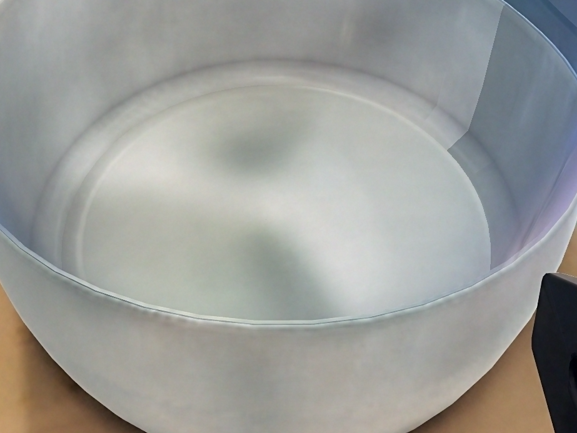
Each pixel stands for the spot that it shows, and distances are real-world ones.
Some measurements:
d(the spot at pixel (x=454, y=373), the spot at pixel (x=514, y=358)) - 6.1 centimeters
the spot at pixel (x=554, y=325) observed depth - 10.6 centimeters
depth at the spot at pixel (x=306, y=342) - 12.9 centimeters
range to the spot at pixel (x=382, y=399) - 14.9 centimeters
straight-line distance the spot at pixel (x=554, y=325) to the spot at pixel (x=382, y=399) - 5.2 centimeters
